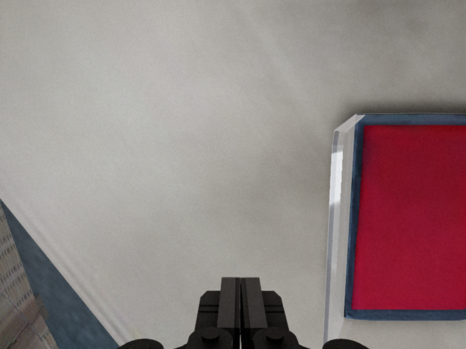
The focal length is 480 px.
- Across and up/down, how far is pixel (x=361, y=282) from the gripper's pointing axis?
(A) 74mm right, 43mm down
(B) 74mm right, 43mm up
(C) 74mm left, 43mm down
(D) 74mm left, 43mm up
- (A)
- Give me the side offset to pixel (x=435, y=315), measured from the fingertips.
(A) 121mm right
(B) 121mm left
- (A)
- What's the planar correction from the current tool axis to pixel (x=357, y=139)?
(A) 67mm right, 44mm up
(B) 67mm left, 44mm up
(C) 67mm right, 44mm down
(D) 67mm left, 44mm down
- (A)
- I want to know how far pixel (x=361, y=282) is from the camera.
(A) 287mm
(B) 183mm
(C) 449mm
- (A)
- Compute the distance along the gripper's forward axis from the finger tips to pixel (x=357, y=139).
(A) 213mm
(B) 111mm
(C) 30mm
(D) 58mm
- (B)
